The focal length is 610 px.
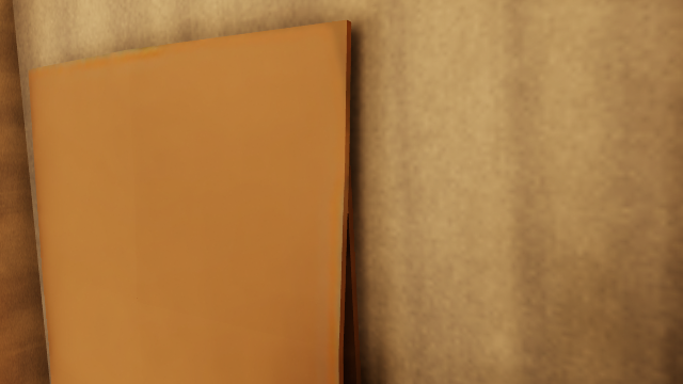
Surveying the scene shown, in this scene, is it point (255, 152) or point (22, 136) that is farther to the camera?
point (22, 136)

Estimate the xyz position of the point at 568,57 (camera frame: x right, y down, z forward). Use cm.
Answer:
(3.4, -2.0, 9.2)

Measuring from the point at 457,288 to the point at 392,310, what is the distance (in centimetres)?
1.5

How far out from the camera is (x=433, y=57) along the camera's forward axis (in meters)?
0.11

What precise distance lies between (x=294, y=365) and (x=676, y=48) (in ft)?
0.28

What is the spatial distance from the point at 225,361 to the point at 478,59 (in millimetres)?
83

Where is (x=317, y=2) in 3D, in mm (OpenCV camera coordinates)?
(-5, -37, 119)

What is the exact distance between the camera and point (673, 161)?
0.09 meters

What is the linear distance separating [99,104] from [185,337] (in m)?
0.06

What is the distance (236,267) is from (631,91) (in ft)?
0.27

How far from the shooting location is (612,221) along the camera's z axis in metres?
0.09

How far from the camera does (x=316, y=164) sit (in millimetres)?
116

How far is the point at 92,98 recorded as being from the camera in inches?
6.16

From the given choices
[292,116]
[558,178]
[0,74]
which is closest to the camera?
[558,178]

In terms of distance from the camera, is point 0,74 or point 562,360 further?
point 0,74

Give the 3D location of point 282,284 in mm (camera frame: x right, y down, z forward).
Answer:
(-12, 19, 122)

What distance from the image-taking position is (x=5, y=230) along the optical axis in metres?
0.19

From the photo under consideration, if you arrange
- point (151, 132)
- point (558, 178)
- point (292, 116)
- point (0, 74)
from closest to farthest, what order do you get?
point (558, 178) < point (292, 116) < point (151, 132) < point (0, 74)

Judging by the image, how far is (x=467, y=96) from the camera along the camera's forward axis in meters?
0.10

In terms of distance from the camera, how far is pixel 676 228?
8.6cm

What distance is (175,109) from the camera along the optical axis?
13.6 cm

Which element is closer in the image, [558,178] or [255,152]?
[558,178]
